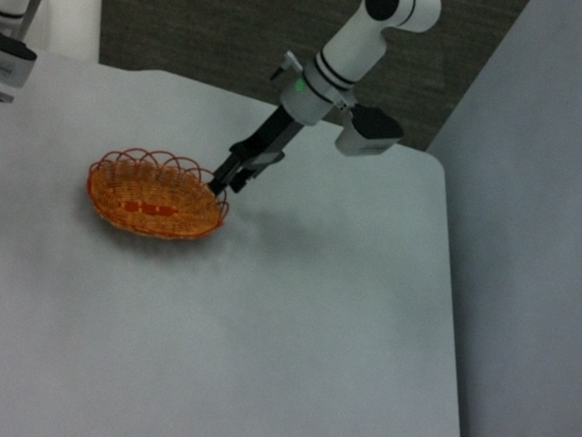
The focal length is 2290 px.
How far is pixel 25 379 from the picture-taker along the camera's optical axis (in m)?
2.60

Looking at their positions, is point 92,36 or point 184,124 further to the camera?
point 92,36

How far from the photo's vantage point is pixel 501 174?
2933 mm

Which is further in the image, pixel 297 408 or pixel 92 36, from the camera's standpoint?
pixel 92 36

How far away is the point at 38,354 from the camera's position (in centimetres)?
263.0

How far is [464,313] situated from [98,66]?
0.57 meters

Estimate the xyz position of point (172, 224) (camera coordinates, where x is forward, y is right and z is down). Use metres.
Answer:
(2.804, -0.145, 0.007)

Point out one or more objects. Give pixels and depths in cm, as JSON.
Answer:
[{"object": "orange basket", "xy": [166, 211], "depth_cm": 281.1}]

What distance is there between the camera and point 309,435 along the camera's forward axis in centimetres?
270.6

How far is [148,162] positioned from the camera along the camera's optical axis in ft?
9.23

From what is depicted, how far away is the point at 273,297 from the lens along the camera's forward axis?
280.6 centimetres

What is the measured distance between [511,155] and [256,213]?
0.33 m

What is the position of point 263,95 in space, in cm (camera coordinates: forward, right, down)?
(402.7, -4.9, -21.6)

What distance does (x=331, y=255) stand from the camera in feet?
9.45

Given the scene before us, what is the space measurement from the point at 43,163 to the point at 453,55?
5.277 ft

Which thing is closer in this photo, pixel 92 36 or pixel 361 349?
pixel 361 349

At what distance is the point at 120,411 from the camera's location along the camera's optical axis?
2626 mm

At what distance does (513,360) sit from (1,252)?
2.074 ft
